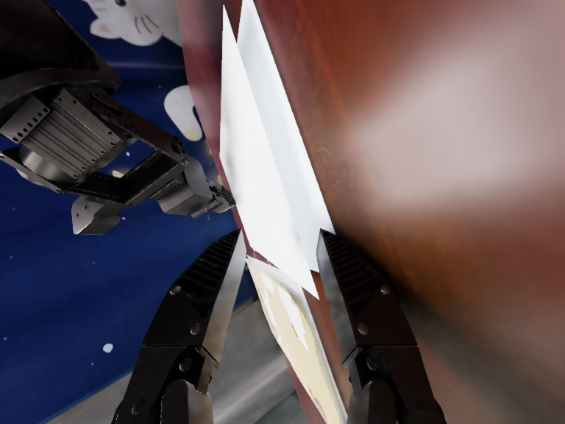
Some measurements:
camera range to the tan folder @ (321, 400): 22 centimeters
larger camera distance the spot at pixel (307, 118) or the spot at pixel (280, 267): the spot at pixel (280, 267)
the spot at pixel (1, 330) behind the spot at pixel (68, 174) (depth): 16 centimeters
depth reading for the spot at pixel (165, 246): 42 centimeters
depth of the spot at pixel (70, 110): 13 centimeters
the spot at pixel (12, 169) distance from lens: 34 centimeters
